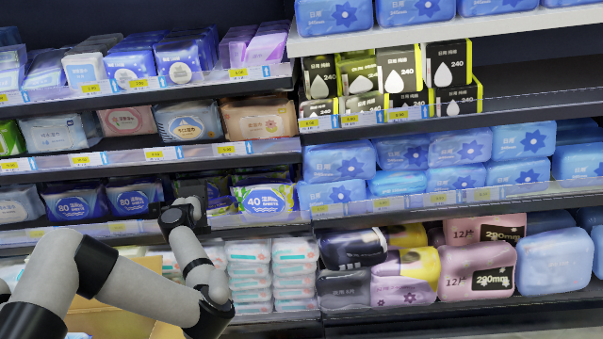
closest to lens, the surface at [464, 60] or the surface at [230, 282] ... The surface at [464, 60].
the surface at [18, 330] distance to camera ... 0.78 m.
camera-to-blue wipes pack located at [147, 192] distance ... 1.64 m.
